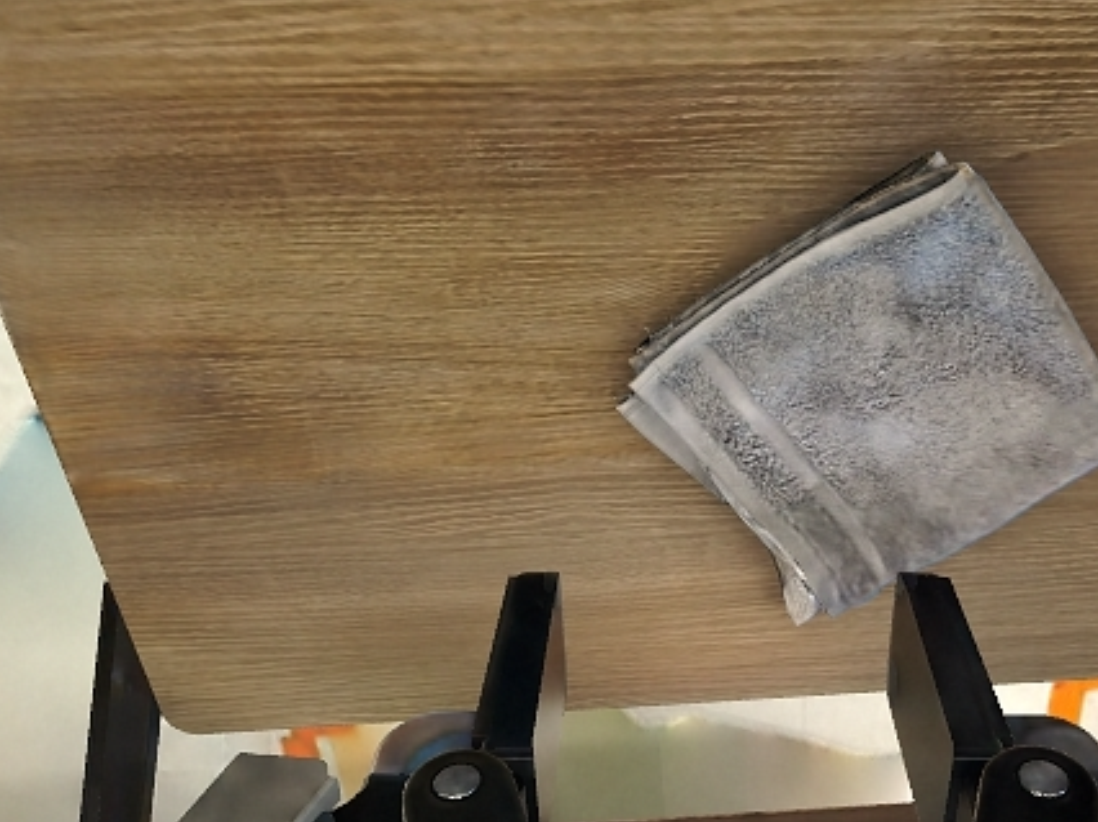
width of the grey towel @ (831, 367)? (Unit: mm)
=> 170
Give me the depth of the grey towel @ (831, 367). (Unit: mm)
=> 492
